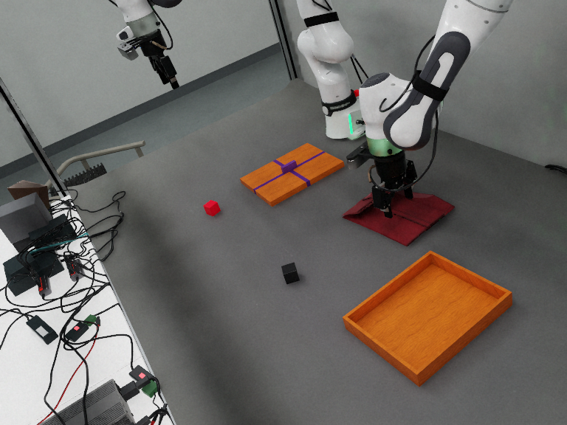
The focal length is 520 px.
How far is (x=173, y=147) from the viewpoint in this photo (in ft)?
7.609

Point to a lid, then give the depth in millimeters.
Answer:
[282,184], 1750 millimeters

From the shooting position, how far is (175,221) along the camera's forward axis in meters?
1.783

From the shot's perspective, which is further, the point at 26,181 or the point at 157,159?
the point at 157,159

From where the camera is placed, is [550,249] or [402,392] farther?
[550,249]

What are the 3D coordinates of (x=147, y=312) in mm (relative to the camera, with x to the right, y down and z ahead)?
(-376, 276, 1425)

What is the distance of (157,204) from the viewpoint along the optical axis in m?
1.923

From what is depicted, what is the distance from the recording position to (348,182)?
1.690 m

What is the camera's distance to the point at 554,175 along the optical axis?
1435mm

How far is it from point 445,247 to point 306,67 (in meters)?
1.427

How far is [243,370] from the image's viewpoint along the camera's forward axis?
1166 mm

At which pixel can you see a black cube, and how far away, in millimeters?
(289, 272), 1343 millimeters

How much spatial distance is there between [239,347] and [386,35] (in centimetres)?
122.3

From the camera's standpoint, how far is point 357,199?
159.6 cm

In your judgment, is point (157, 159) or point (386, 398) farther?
point (157, 159)

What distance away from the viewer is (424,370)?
39.43 inches

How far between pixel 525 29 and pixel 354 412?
1.045m

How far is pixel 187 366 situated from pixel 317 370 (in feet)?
1.048

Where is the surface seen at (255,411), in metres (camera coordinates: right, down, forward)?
(-0.059, 0.412, 1.070)

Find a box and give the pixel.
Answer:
[435,326]
